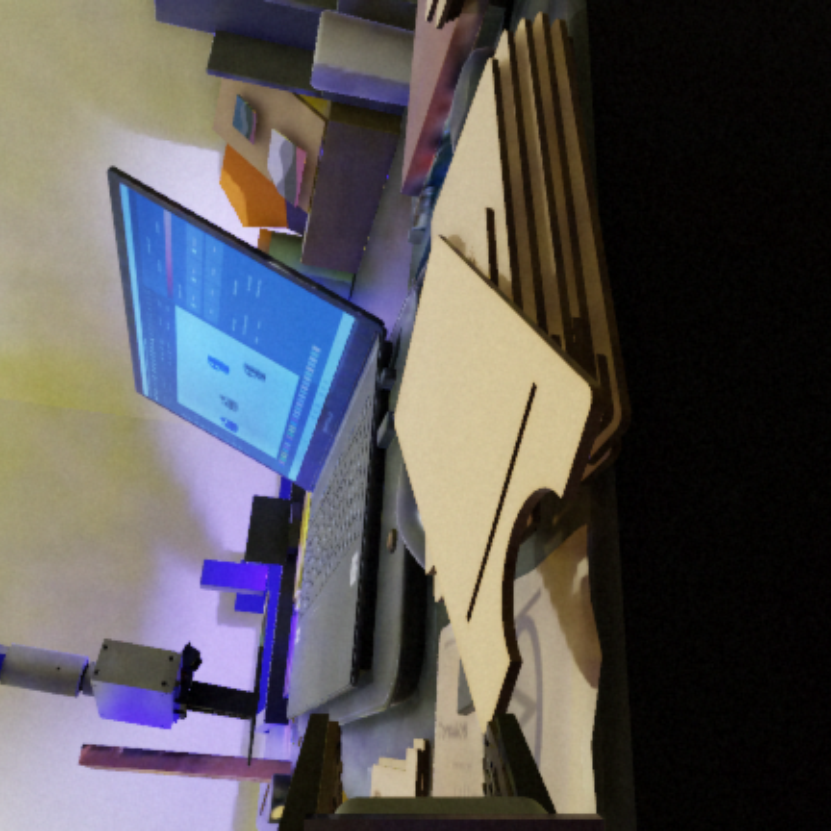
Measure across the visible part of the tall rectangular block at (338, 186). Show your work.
Actual size ≈ 7.6 cm
Edge pixels: (315, 182), (382, 194)
Size in pixels = √((382 - 315)² + (194 - 182)²) = 68 px
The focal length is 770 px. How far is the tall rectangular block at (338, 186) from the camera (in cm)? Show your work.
Depth = focal length × actual size / size in pixels = 770 × 7.6 / 68 = 86.1 cm
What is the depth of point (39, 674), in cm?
82.4
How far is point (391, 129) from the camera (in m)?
0.789
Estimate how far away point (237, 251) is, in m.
0.555
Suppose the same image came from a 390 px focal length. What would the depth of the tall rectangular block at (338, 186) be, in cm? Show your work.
Depth = focal length × actual size / size in pixels = 390 × 7.6 / 68 = 43.6 cm
